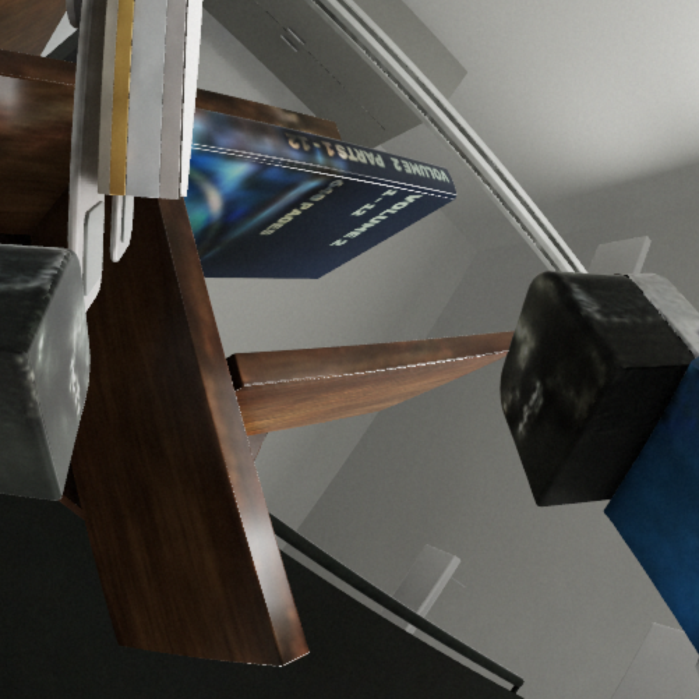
Weighing point <331, 689> against point <67, 670> for camera distance, the nearer is point <67, 670>.
Weighing point <117, 203> against point <278, 530> for camera distance, the nearer is point <117, 203>.
Weighing point <122, 130> against point <274, 562> for camera distance, the nearer is point <122, 130>.
In this image, the depth of point <149, 31> is roughly 7.4 cm.
Point <117, 203> lies at a distance from point <274, 562> of about 15.2 cm.
Between point <122, 130> and point <331, 689>, the distance is 82.0 cm.
